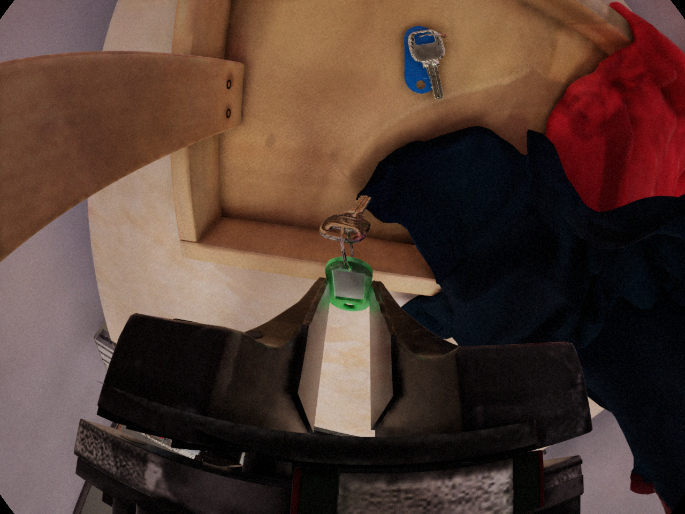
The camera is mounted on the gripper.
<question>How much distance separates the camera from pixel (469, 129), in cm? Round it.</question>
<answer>16 cm</answer>
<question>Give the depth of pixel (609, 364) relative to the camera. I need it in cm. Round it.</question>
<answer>16 cm</answer>
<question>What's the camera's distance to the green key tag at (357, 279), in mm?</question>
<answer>136 mm</answer>
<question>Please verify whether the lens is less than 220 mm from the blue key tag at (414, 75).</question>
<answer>Yes</answer>
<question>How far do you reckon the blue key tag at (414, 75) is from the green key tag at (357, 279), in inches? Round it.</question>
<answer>6 in</answer>
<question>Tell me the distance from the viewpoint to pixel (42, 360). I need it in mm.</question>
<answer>240 mm</answer>
